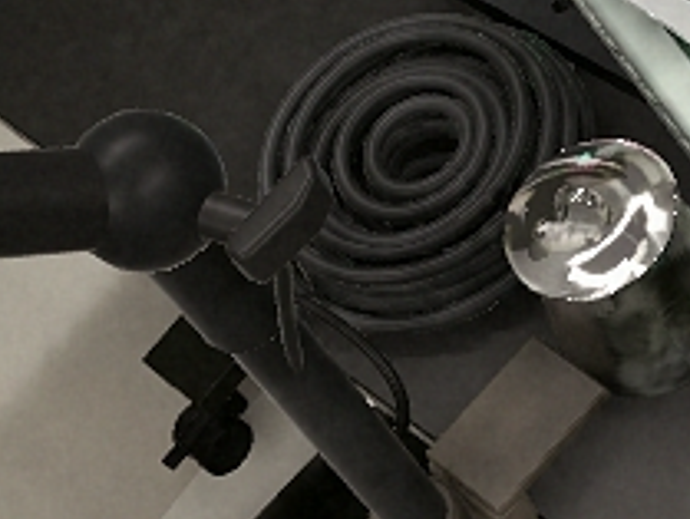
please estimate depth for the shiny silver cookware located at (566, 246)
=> 2.2 ft
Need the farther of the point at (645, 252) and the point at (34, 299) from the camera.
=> The point at (34, 299)
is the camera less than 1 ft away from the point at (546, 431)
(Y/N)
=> N
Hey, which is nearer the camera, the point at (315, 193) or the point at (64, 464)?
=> The point at (315, 193)
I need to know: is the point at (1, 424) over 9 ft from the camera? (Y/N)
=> N
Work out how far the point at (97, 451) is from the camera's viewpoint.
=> 5.8 ft
